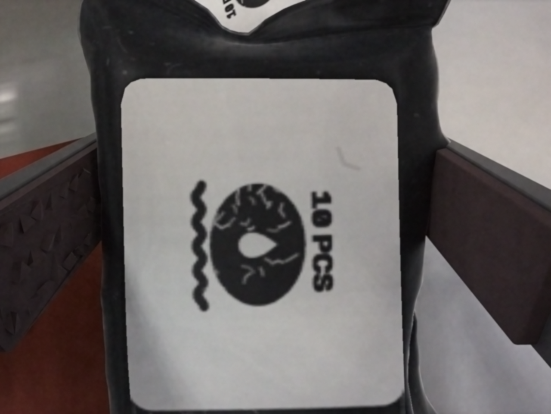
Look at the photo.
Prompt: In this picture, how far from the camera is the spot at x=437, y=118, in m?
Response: approximately 0.079 meters

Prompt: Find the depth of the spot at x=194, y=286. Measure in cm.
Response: approximately 7.0 centimeters

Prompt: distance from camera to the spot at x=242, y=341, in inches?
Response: approximately 2.8 inches

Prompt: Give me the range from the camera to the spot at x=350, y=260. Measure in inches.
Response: approximately 2.8 inches

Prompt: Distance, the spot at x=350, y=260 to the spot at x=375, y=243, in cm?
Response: approximately 0.6 centimeters

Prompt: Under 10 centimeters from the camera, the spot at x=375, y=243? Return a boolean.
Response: true

